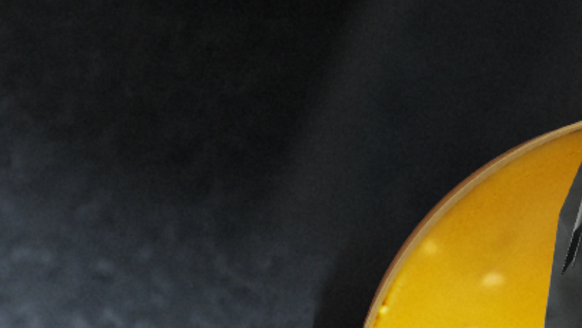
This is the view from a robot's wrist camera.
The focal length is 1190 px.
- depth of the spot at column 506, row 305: 8.3 in
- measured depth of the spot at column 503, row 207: 8.3 in
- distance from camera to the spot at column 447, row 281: 8.3 in
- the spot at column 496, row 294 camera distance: 8.3 in
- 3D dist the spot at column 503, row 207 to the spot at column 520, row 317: 0.8 in
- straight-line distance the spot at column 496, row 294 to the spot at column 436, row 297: 0.4 in
